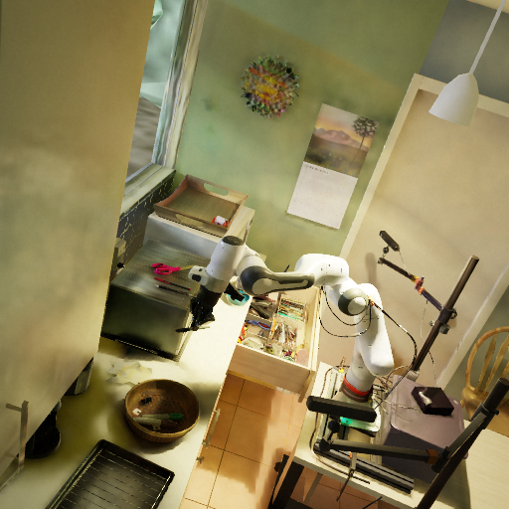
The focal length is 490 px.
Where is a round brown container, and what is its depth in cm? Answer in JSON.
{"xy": [178, 402], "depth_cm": 170.5}
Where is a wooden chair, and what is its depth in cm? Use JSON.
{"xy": [471, 394], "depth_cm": 273.1}
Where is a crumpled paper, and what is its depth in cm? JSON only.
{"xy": [124, 370], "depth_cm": 175.9}
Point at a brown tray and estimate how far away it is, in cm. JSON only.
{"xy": [185, 198], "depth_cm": 249.8}
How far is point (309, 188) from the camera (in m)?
2.66
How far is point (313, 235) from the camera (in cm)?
278.3
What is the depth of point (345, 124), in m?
2.49
